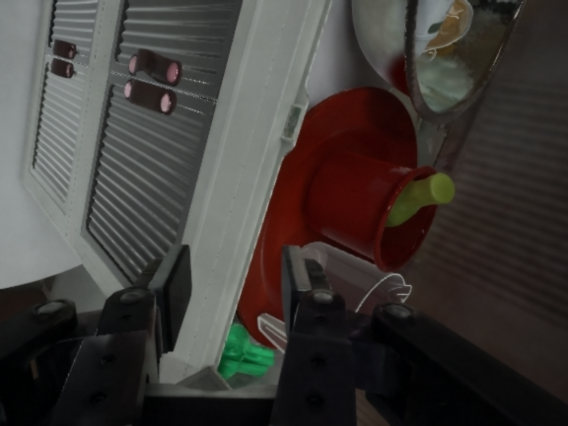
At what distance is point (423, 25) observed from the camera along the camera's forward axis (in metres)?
0.23

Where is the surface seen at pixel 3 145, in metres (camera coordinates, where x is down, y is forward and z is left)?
(-0.117, 0.572, 0.487)

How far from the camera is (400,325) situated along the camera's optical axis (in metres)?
0.08

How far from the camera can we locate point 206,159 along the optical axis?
0.26 m

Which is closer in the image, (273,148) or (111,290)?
(273,148)

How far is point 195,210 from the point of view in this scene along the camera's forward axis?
0.869 feet

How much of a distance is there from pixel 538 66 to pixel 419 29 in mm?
231

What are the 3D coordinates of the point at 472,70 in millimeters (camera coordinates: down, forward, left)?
(-127, 336, -165)

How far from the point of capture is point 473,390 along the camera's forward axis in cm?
6.6

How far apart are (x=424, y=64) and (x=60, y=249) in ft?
2.41

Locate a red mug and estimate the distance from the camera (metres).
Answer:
(334, 190), 0.297 metres

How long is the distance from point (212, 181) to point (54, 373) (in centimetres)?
18.3

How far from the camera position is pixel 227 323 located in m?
0.26

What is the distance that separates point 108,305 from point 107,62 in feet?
1.24

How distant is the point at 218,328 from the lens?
253mm

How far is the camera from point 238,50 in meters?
0.24

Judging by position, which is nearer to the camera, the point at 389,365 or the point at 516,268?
the point at 389,365

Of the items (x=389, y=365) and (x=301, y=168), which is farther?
(x=301, y=168)
